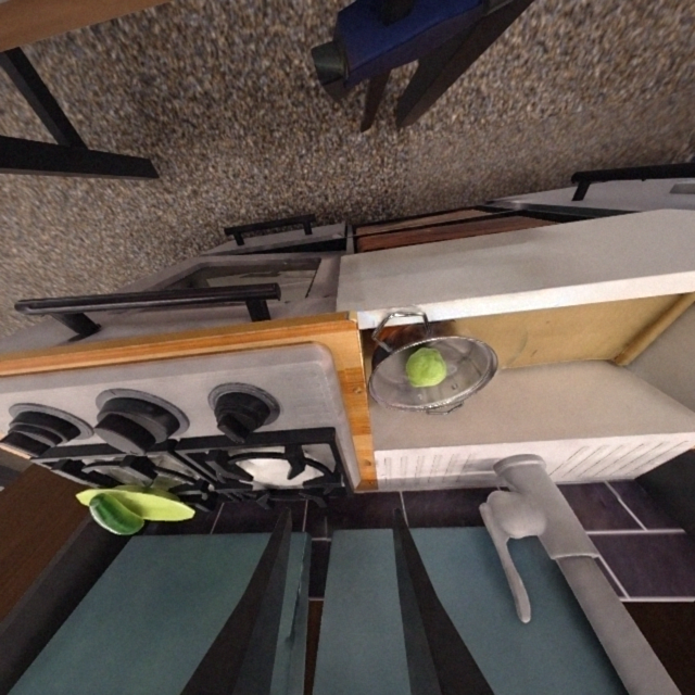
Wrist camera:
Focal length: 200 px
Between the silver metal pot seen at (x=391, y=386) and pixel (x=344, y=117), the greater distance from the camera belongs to pixel (x=344, y=117).
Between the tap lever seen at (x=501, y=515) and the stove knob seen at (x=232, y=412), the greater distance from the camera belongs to the tap lever.
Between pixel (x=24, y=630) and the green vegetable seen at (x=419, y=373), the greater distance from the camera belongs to pixel (x=24, y=630).
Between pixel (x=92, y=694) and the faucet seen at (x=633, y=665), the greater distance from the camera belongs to pixel (x=92, y=694).
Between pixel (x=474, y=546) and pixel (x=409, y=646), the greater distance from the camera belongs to pixel (x=474, y=546).
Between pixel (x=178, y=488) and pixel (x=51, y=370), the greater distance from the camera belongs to pixel (x=178, y=488).
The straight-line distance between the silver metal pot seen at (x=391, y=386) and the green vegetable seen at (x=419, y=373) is 2 inches.
